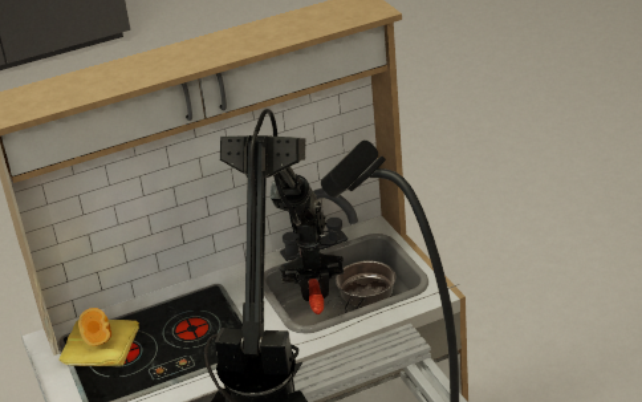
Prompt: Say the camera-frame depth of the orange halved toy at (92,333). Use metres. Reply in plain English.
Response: Roughly 1.78m.

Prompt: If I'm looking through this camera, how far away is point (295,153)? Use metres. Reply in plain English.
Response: 1.48m or so.

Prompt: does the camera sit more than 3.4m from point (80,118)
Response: No

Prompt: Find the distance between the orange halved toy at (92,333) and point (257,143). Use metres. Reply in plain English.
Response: Straight line: 0.49m.

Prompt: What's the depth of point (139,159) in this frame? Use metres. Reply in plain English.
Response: 1.78m, roughly.

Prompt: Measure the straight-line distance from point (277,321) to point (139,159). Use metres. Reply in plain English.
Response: Somewhere around 0.33m.

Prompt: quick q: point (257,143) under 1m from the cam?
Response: No

